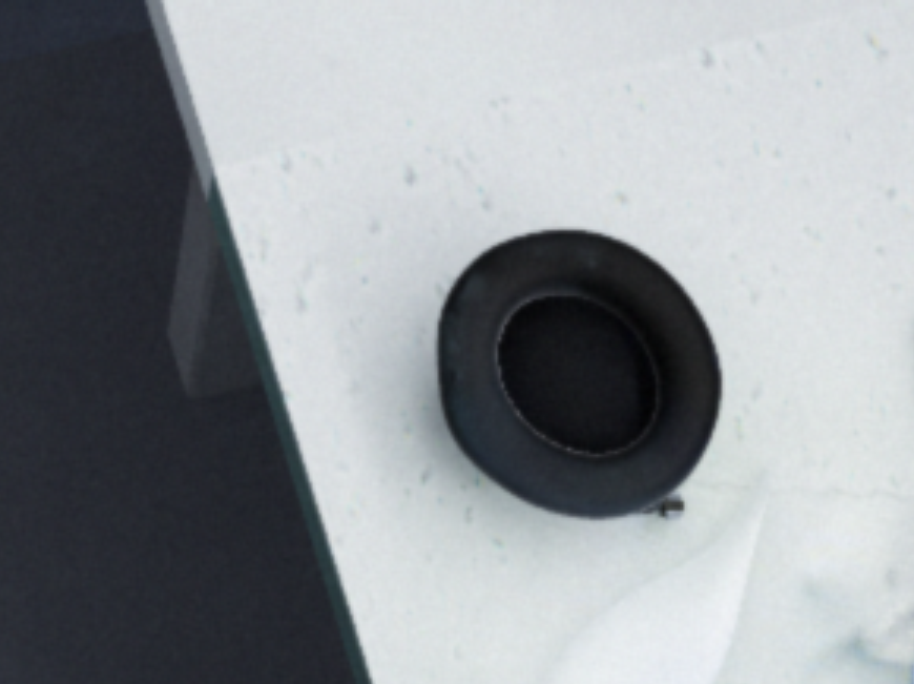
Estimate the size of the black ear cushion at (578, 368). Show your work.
True span ≈ 9.4 cm
Edge pixels: (578, 230), (578, 520)
Span in the image = 520 - 230 = 290 px
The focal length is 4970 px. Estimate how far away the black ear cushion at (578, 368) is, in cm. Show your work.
Depth = focal length * true span / span in the image = 4970 * 9.4 / 290 = 161.1 cm
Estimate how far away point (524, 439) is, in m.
1.603
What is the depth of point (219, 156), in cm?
168.5
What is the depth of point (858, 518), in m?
1.647
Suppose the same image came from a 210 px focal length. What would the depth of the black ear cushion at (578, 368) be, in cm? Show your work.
Depth = focal length * true span / span in the image = 210 * 9.4 / 290 = 6.8 cm
